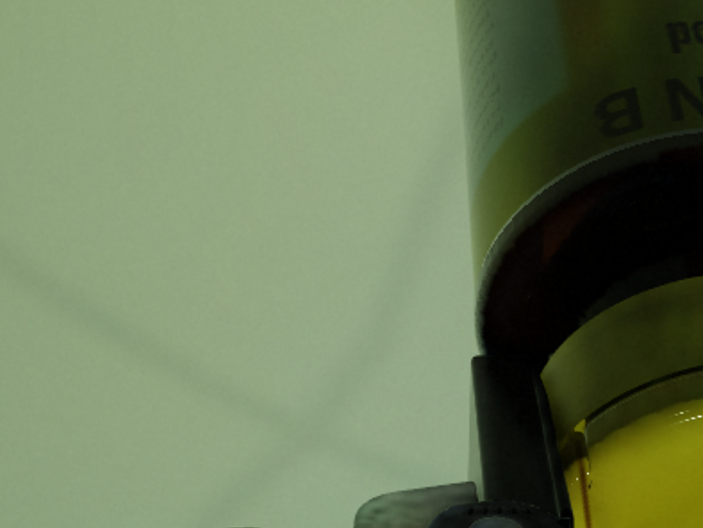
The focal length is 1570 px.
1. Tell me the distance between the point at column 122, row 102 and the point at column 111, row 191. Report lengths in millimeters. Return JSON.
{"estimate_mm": 22}
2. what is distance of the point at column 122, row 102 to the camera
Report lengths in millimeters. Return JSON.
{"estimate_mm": 292}
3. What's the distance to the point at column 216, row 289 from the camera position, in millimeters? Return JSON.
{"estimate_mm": 324}
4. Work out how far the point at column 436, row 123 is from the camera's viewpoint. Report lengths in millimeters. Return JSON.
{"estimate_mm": 291}
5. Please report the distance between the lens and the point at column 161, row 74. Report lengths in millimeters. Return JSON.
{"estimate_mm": 287}
